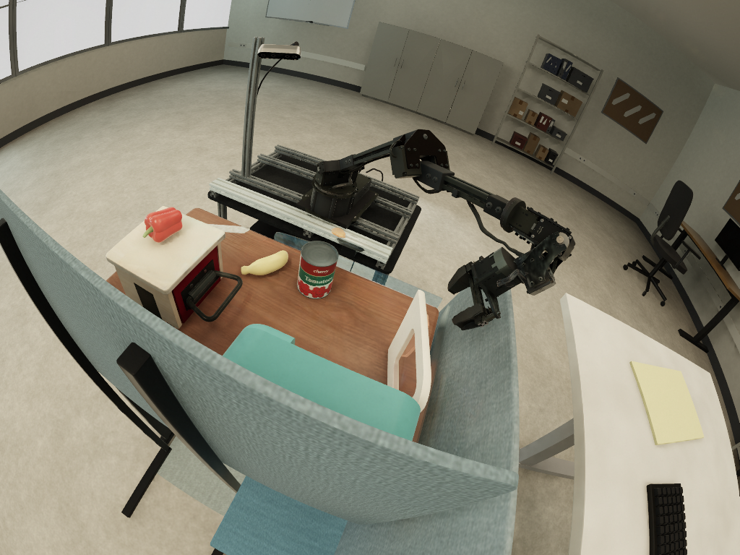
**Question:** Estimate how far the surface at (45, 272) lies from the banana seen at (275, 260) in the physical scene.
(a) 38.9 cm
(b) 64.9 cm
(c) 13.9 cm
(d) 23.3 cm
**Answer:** (a) 38.9 cm

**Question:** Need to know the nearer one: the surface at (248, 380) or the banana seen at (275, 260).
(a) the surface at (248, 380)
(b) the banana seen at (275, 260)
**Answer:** (a) the surface at (248, 380)

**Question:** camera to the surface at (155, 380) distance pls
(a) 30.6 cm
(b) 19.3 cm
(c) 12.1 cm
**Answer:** (b) 19.3 cm

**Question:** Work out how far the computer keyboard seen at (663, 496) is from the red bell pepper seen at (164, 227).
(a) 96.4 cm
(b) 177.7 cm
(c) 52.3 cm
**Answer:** (a) 96.4 cm

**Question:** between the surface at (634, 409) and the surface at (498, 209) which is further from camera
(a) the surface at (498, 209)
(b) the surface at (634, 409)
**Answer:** (b) the surface at (634, 409)

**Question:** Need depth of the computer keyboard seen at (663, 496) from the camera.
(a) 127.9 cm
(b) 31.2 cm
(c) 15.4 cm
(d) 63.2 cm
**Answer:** (b) 31.2 cm

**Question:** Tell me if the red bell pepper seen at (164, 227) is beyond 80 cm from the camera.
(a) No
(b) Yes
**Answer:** (a) No

